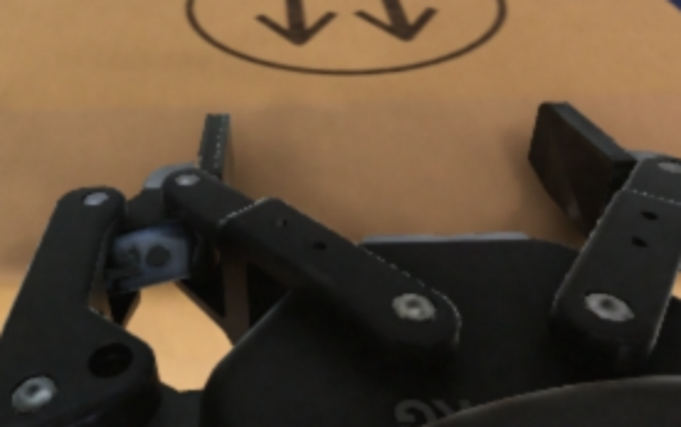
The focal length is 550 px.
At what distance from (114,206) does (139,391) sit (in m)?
0.045

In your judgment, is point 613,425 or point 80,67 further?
point 80,67

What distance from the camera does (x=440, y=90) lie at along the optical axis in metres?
0.193

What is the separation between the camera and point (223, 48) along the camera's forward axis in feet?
0.673

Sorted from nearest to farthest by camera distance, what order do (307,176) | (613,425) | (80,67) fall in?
(613,425) < (307,176) < (80,67)

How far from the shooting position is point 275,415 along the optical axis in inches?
2.77

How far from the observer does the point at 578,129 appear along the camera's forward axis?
145 mm

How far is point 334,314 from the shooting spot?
82 millimetres

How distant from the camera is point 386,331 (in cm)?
7.6

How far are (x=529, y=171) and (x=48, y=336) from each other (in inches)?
5.37

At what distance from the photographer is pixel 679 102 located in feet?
0.641

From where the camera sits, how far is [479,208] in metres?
0.157

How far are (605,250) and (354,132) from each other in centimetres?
9.6

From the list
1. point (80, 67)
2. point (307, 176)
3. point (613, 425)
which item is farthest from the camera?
point (80, 67)

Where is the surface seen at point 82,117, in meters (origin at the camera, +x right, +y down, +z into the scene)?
(-0.087, -0.032, 0.171)

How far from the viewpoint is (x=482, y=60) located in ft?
0.680

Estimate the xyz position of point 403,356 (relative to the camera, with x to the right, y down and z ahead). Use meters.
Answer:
(0.007, 0.018, 0.076)

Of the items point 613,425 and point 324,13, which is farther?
point 324,13

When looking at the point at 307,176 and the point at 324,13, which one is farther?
the point at 324,13

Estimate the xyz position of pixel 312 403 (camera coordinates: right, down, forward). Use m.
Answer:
(-0.004, 0.024, 0.072)

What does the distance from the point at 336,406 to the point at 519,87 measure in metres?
0.154

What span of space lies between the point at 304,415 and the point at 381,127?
0.120 metres

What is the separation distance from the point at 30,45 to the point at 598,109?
0.209 m
